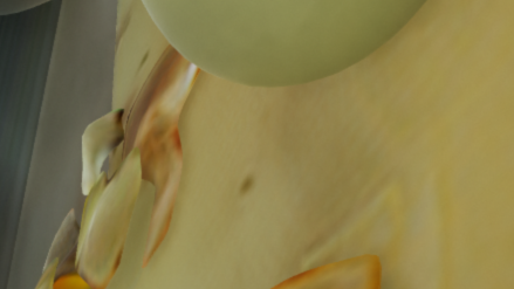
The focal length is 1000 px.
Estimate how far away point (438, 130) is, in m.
0.150
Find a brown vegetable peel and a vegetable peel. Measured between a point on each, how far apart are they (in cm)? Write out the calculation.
Brown vegetable peel: pixel (163, 111), depth ≈ 27.2 cm
Vegetable peel: pixel (110, 204), depth ≈ 27.4 cm
Difference in the image plane ≈ 2.9 cm
Depth difference = 27.4 - 27.2 = 0.2 cm
Total distance = √(difference in the image plane² + depth difference²) = √(2.9² + 0.2²) = 2.9 cm
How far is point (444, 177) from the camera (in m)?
0.145
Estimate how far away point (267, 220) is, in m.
0.197
